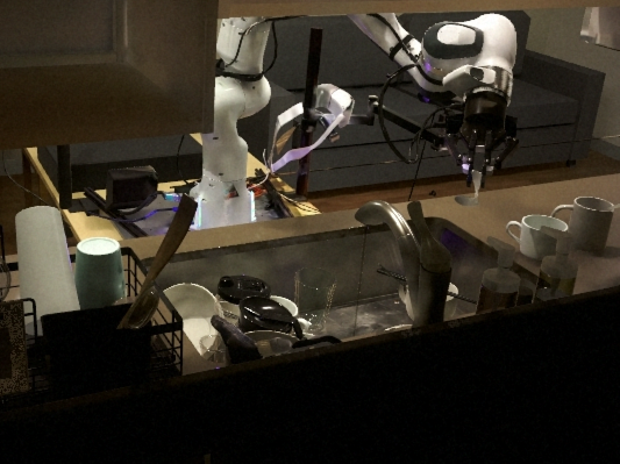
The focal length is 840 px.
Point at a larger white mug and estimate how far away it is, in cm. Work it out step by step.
Location: (585, 228)
Edges: (573, 248), (586, 196)
Apparent span = √((586 − 573)² + (248 − 196)²) = 54 px
Physical span ≈ 11.7 cm
Distance = focal length × physical span / apparent span = 840 × 11.7 / 54 = 182.0 cm
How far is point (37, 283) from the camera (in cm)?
123.6
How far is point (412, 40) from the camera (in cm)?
172.3
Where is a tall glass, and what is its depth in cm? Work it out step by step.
Location: (307, 291)
Edges: (315, 267), (315, 330)
Apparent span = 330 − 267 = 63 px
Physical span ≈ 13.1 cm
Distance = focal length × physical span / apparent span = 840 × 13.1 / 63 = 174.7 cm
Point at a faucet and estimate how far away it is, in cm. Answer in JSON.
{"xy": [432, 293], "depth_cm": 131.7}
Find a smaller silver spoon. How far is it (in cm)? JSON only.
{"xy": [465, 199], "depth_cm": 160.6}
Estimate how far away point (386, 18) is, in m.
1.711
